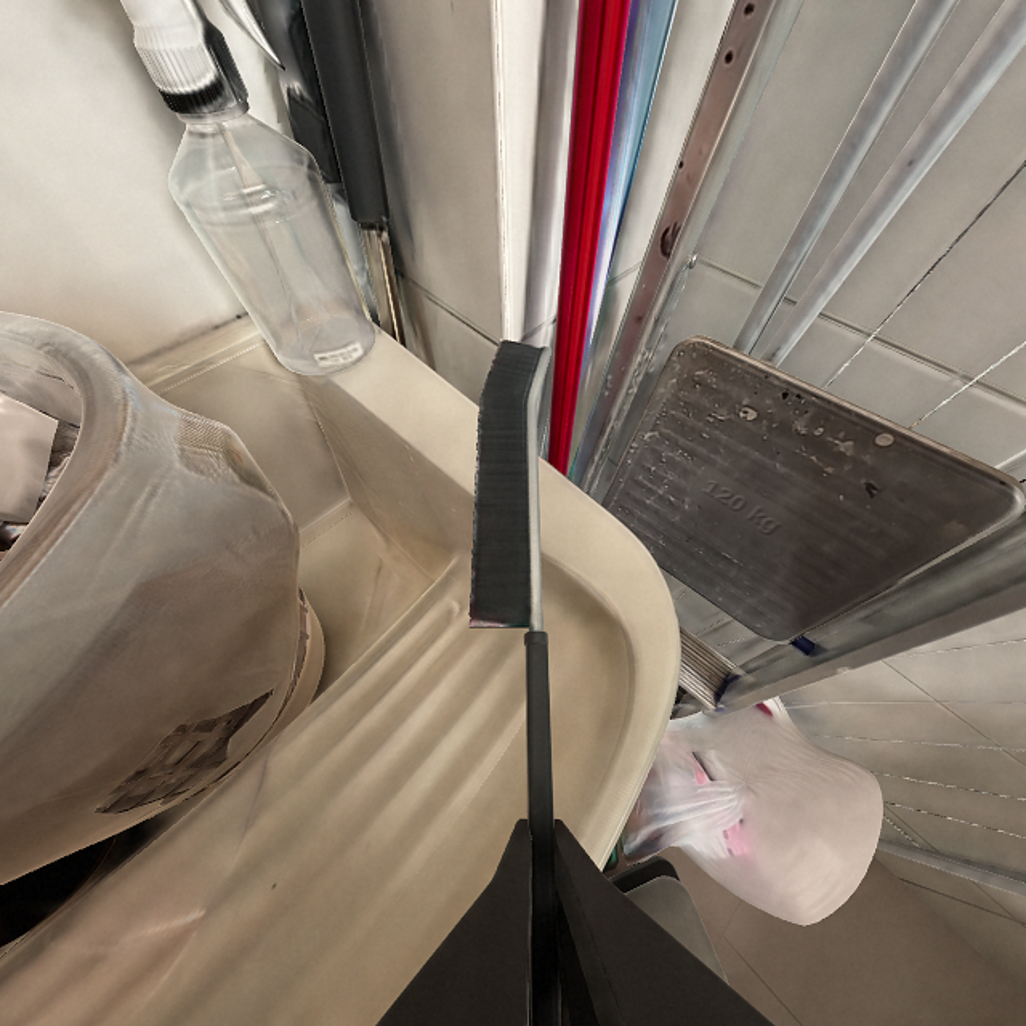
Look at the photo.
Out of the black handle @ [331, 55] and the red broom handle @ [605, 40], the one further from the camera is the black handle.
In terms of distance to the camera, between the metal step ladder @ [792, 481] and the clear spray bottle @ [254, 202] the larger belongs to the metal step ladder.
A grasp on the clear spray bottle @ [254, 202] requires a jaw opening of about 3 inches.
